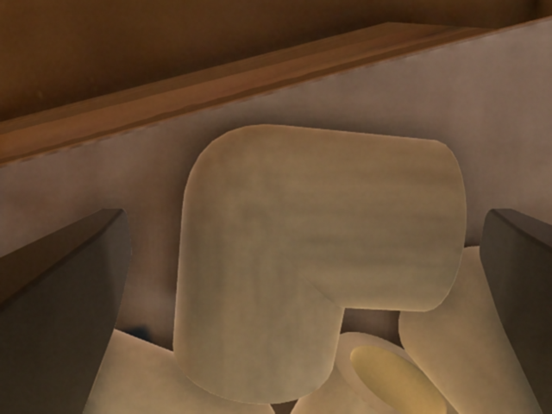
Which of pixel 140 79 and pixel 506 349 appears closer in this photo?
pixel 506 349

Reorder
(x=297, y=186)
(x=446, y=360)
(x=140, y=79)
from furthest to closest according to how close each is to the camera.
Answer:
(x=140, y=79) > (x=446, y=360) > (x=297, y=186)

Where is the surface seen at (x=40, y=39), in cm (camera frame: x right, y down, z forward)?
(-9.1, -6.5, 21.7)

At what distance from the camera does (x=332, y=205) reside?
0.295 feet

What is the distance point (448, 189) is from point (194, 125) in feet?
0.170

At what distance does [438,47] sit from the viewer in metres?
0.114

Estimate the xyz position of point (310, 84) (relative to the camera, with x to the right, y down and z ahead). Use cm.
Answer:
(0.7, -2.5, 11.4)

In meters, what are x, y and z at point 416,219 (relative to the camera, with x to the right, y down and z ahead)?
(0.023, 0.002, 0.092)

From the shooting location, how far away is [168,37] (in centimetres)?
22.3

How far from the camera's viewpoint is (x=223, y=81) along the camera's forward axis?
0.568 feet

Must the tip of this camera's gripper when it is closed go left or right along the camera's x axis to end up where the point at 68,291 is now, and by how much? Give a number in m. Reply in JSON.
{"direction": "left", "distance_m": 0.035}

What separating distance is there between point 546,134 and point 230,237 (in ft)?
0.255

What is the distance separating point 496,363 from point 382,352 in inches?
1.44

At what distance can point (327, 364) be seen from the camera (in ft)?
0.349

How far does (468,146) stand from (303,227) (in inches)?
2.10

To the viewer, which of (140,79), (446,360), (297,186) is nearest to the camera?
(297,186)

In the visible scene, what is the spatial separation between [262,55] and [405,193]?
0.462 ft

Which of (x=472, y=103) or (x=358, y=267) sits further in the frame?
(x=472, y=103)

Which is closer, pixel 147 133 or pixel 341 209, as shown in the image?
pixel 341 209

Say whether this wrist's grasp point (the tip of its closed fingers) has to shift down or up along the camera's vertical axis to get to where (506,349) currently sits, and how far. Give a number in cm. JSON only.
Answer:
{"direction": "down", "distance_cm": 2.0}

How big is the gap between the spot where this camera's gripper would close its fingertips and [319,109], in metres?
0.027

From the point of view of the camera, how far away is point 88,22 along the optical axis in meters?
0.217

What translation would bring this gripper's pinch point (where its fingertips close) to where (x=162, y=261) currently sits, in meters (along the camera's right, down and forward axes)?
(-0.031, 0.007, 0.017)

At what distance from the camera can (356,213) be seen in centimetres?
9.0

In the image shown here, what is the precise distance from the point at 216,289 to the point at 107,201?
38 mm

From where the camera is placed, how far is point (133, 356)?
11.2 cm

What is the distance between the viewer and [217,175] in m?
0.092
